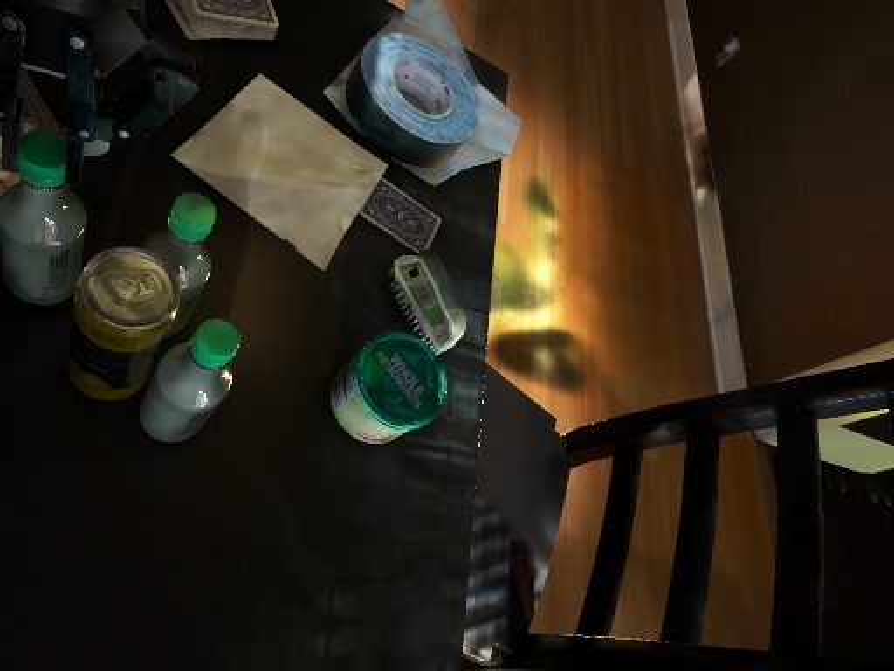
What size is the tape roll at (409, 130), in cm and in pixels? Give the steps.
Actual size ≈ 14.6 cm
Edge pixels: (359, 56), (461, 144)
Size in the image = √((461 − 359)² + (144 − 56)²) = 135 px
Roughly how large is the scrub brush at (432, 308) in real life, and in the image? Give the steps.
Actual size ≈ 10.7 cm
Edge pixels: (406, 255), (452, 347)
Size in the image = √((452 − 406)² + (347 − 255)²) = 103 px
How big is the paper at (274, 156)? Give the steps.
Actual size ≈ 16.5 cm
Edge pixels: (217, 113), (354, 216)
Size in the image = √((354 − 217)² + (216 − 113)²) = 171 px
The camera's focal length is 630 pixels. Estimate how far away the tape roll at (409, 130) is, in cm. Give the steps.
Distance from the camera = focal length × actual size / size in the image = 630 × 14.6 / 135 = 68.1 cm
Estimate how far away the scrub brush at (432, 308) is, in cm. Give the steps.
Distance from the camera = focal length × actual size / size in the image = 630 × 10.7 / 103 = 65.4 cm
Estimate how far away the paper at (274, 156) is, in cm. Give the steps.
Distance from the camera = focal length × actual size / size in the image = 630 × 16.5 / 171 = 60.8 cm
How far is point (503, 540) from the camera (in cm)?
95.0
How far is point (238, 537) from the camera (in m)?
0.490
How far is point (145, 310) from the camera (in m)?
0.377
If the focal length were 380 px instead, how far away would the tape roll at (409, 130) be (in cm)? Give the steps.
Distance from the camera = focal length × actual size / size in the image = 380 × 14.6 / 135 = 41.1 cm
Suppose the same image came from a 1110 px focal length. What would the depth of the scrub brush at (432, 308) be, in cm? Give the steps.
Distance from the camera = focal length × actual size / size in the image = 1110 × 10.7 / 103 = 115.3 cm
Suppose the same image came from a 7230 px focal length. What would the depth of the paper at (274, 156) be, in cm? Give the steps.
Distance from the camera = focal length × actual size / size in the image = 7230 × 16.5 / 171 = 697.6 cm
